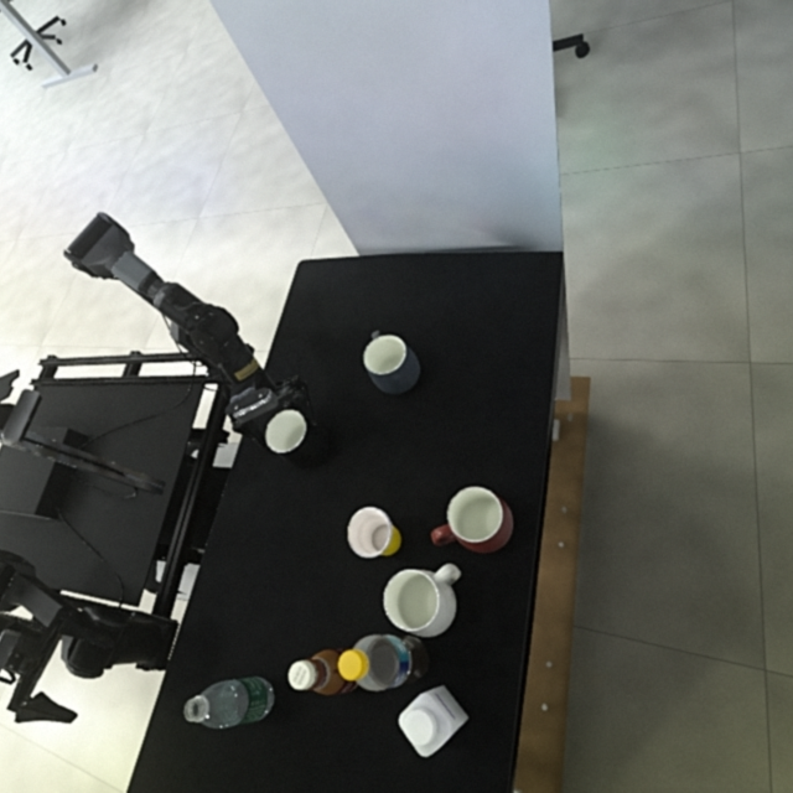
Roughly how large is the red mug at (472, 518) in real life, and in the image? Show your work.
Actual size ~ 9.6 cm
Edges: (447, 514), (512, 526)
Size in the image = sqrt((512 - 447)**2 + (526 - 514)**2) = 66 px
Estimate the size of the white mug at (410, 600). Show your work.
Actual size ~ 10.9 cm
Edges: (384, 600), (455, 600)
Size in the image = 455 - 384 = 71 px
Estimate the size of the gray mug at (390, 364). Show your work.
Actual size ~ 11.0 cm
Edges: (370, 344), (412, 386)
Size in the image = sqrt((412 - 370)**2 + (386 - 344)**2) = 59 px
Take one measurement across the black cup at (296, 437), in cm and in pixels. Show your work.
Actual size ~ 12.4 cm
Edges: (273, 417), (323, 459)
Size in the image = sqrt((323 - 273)**2 + (459 - 417)**2) = 65 px
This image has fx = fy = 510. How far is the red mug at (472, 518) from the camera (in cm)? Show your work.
Depth = focal length * actual size / size in the image = 510 * 9.6 / 66 = 74.2 cm
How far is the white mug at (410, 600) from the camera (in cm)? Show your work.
Depth = focal length * actual size / size in the image = 510 * 10.9 / 71 = 78.3 cm
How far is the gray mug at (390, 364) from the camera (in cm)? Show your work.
Depth = focal length * actual size / size in the image = 510 * 11.0 / 59 = 95.1 cm
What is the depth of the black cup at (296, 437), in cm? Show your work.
Depth = focal length * actual size / size in the image = 510 * 12.4 / 65 = 97.3 cm
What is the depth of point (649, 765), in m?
1.183
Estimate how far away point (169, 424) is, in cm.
124.3
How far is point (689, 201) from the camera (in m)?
1.717
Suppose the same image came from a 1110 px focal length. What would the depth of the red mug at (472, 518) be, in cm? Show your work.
Depth = focal length * actual size / size in the image = 1110 * 9.6 / 66 = 161.5 cm
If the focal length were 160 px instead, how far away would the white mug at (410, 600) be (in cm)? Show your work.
Depth = focal length * actual size / size in the image = 160 * 10.9 / 71 = 24.6 cm
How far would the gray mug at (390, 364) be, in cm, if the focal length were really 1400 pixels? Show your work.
Depth = focal length * actual size / size in the image = 1400 * 11.0 / 59 = 261.0 cm
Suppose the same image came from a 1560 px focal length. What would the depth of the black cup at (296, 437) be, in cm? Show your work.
Depth = focal length * actual size / size in the image = 1560 * 12.4 / 65 = 297.6 cm
